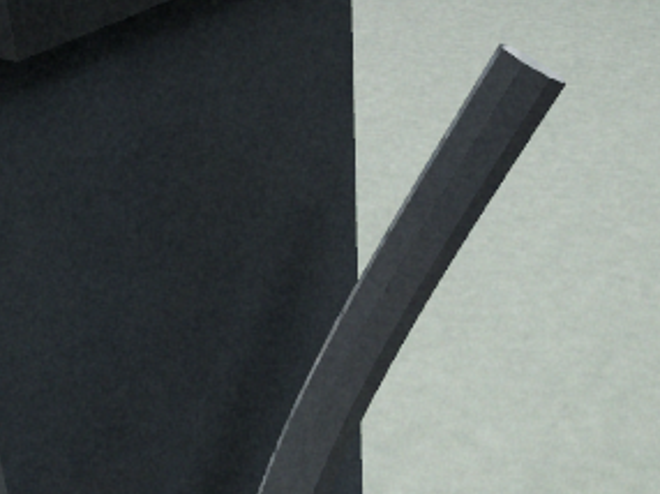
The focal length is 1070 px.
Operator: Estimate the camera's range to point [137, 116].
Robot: about 22.0 cm
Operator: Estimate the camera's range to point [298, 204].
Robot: about 28.5 cm
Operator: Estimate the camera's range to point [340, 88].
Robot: about 29.0 cm
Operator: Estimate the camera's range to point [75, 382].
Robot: about 22.1 cm
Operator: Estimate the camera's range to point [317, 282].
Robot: about 30.3 cm
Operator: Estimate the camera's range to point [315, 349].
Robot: about 31.1 cm
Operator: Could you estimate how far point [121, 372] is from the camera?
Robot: about 23.4 cm
